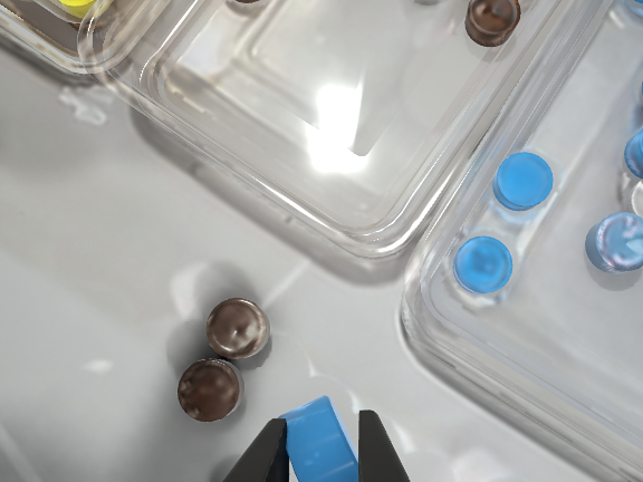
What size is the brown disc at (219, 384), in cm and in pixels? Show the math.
Actual span ≈ 2.1 cm
Edge pixels: (179, 404), (241, 374)
Span in pixels = √((241 - 179)² + (404 - 374)²) = 69 px
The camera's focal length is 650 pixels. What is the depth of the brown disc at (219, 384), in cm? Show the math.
Depth = focal length × actual span / span in pixels = 650 × 2.1 / 69 = 19.8 cm
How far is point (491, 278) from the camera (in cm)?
21.2
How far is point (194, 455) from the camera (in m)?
0.214
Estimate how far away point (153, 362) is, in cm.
21.9
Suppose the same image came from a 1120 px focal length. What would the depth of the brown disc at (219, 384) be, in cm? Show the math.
Depth = focal length × actual span / span in pixels = 1120 × 2.1 / 69 = 34.1 cm
